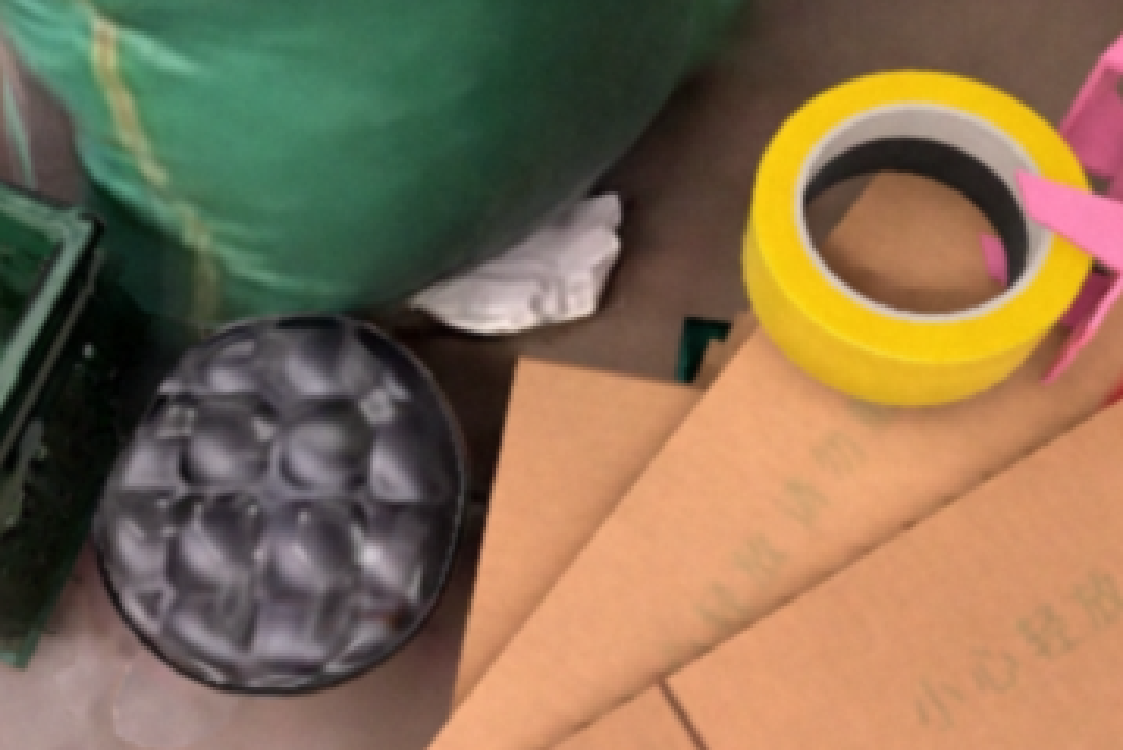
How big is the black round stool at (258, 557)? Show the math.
Physical size ≈ 30.8 cm
Edges: (179, 677), (400, 345)
Size in the image = √((400 - 179)² + (677 - 345)²) = 399 px
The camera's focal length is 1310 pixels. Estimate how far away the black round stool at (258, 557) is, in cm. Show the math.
Distance = focal length · physical size / size in the image = 1310 · 30.8 / 399 = 101.1 cm
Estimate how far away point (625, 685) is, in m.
0.436
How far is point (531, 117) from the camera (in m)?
0.980
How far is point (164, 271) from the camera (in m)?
1.174
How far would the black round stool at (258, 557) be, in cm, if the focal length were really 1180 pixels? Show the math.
Distance = focal length · physical size / size in the image = 1180 · 30.8 / 399 = 91.1 cm
